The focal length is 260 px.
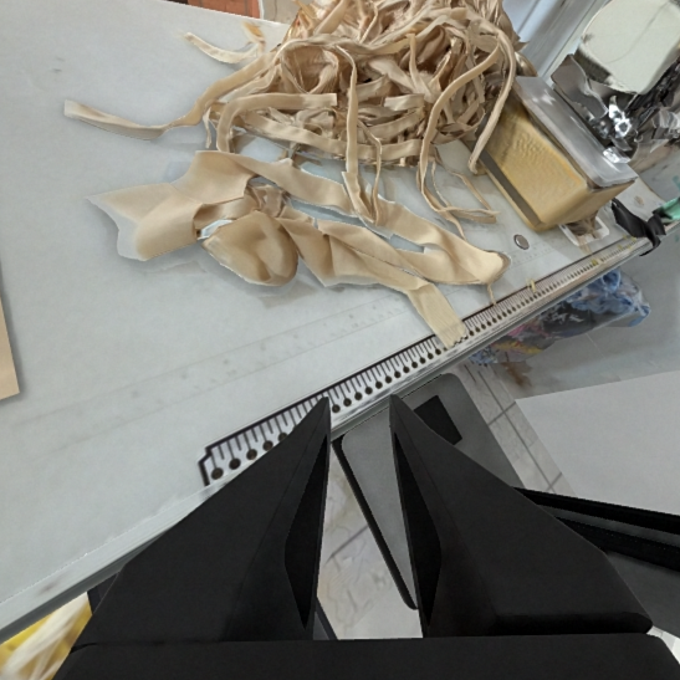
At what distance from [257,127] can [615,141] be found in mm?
447

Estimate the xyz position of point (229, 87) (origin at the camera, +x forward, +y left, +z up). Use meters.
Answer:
(0.272, 0.114, 0.271)

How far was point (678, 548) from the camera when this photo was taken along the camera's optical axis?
1.105 ft

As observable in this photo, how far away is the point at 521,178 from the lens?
335 millimetres

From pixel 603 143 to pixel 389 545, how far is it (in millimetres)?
909

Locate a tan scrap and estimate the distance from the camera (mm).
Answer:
(270, 234), 197 mm

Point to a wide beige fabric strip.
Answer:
[144, 238]

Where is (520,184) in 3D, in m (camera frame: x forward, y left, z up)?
(0.340, -0.259, 0.223)

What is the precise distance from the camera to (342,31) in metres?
0.271

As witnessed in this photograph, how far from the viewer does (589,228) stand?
1.228 ft

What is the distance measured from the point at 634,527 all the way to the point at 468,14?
0.739m

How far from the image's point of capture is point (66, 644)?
557 millimetres

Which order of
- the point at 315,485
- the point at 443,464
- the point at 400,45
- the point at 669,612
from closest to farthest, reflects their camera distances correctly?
the point at 443,464 → the point at 315,485 → the point at 400,45 → the point at 669,612

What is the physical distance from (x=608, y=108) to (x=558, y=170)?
10.9 cm

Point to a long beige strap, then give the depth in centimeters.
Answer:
(490, 47), 24.7 centimeters

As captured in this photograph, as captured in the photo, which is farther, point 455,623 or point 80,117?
point 80,117

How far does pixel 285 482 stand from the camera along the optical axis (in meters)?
0.057

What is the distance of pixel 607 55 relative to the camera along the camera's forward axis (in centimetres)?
26.9

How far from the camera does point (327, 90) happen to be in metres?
0.280

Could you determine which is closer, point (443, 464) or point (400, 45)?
point (443, 464)
